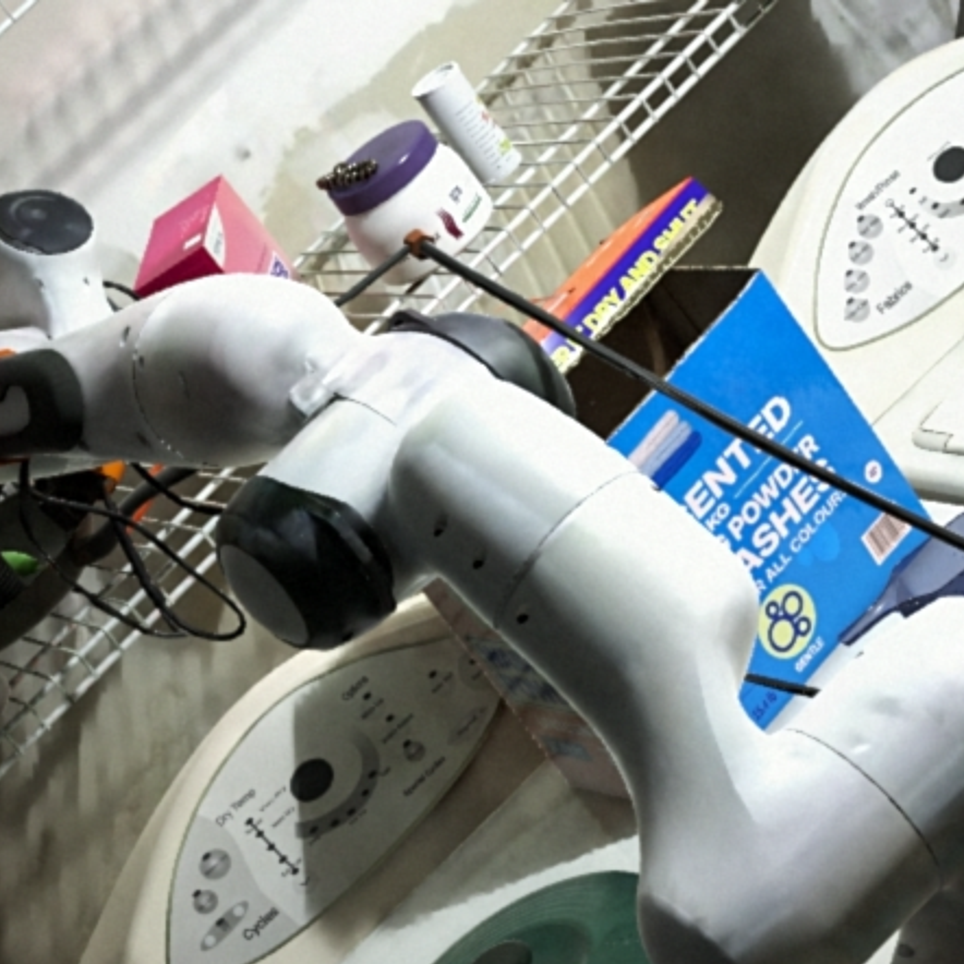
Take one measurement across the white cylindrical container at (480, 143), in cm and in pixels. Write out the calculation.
True span ≈ 8.6 cm
Edges: (441, 89), (505, 178)
Span in pixels = √((505 − 441)² + (178 − 89)²) = 110 px
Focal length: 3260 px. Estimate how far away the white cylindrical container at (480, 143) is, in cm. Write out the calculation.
Depth = focal length × true span / span in pixels = 3260 × 8.6 / 110 = 254.9 cm
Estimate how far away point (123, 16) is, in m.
2.609
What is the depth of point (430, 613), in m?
2.437
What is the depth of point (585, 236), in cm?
282.2
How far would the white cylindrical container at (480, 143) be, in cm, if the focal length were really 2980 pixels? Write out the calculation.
Depth = focal length × true span / span in pixels = 2980 × 8.6 / 110 = 233.0 cm
